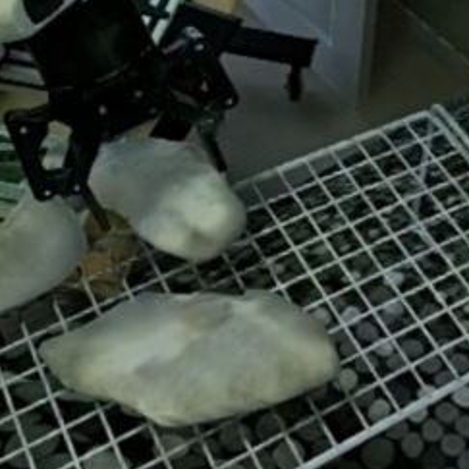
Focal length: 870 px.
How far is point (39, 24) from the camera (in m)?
0.472
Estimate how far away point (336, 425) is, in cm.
80.1
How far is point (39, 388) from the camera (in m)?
0.835
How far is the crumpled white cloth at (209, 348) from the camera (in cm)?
60.9
